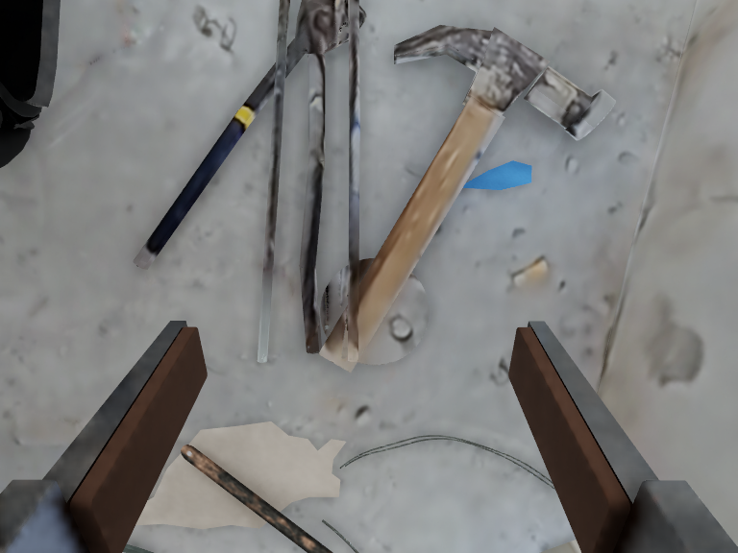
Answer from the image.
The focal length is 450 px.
1. camera to the long narrow strips at x=351, y=344 distance pls
A rough figure will do.
11 in.
2. Quick one: depth of the small blue plastic scrap at x=519, y=172? A rough figure will do.
12 in.
3. How far are the small blue plastic scrap at x=519, y=172 and the torn beige paper at x=264, y=473 from each other? A rough figure will do.
12 in.
4. How far back from the lens is the spot at x=148, y=246? A rough figure will do.
12 in.
5. I'd like the distance from the camera to the torn beige paper at x=264, y=473. A rough figure will do.
14 in.
6. What is the true 3D distance from the long rusty metal strip at x=242, y=493 to the long narrow strips at x=351, y=344? A rough figure will do.
6 in.
7. whats closer to the camera the spot at x=27, y=508 or the long rusty metal strip at x=242, y=493
The spot at x=27, y=508.
